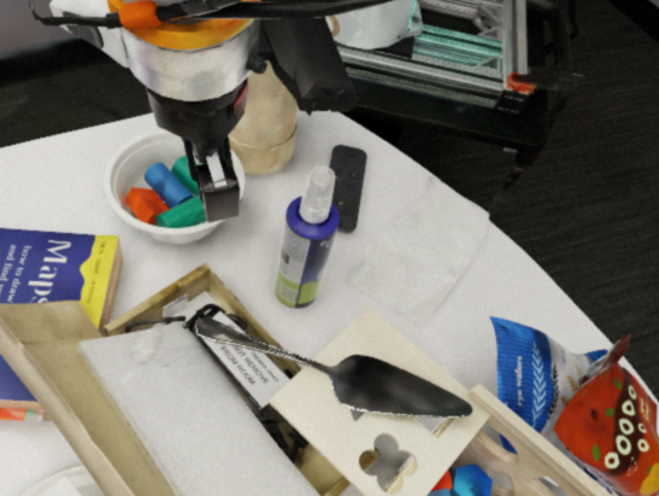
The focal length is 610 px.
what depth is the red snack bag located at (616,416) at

56.6 cm

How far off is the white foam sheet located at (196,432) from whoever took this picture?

50.3 cm

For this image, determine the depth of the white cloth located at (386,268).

72.5 cm

